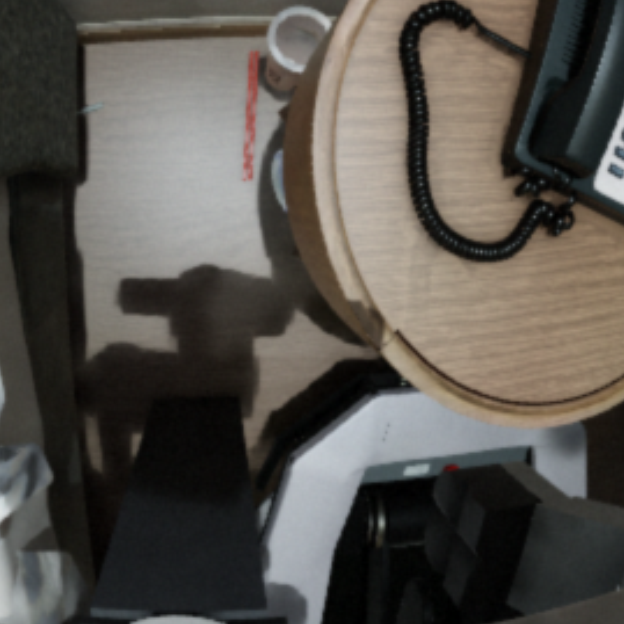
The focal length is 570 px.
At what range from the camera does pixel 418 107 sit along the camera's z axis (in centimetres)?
34.5

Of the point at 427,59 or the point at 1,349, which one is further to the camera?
the point at 1,349

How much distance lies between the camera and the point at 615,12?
28.9cm

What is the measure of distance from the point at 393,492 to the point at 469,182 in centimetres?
52.3

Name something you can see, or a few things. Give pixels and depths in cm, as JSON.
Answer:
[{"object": "black coiled phone cord", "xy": [418, 186], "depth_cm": 35.3}, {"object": "black phone handset", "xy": [590, 121], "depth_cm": 31.3}]

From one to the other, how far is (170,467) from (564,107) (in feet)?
1.870

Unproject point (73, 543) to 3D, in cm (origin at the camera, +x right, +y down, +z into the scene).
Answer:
(-32.4, 34.9, 73.8)

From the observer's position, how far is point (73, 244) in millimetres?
844

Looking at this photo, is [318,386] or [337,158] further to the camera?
[318,386]

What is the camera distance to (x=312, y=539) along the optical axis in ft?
2.328

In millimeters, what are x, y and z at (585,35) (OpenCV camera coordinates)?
(195, -173, 329)

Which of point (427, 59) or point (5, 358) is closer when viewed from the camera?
point (427, 59)

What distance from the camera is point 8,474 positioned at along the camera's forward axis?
410 millimetres

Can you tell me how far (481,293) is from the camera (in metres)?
0.390

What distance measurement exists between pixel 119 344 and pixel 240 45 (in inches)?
20.50

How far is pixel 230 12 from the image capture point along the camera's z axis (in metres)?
0.738

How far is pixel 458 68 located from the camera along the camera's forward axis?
0.358 meters

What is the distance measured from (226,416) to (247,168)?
382 mm
